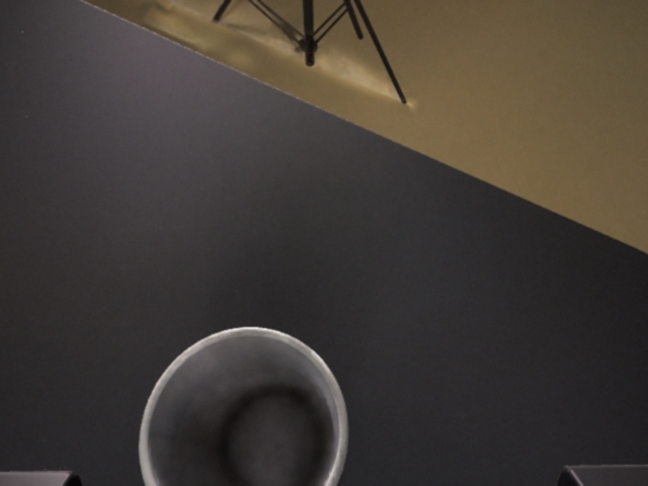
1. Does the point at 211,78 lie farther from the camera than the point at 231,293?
yes
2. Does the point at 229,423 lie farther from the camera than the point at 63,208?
no
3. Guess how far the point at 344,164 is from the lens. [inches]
It's 15.7 inches away.
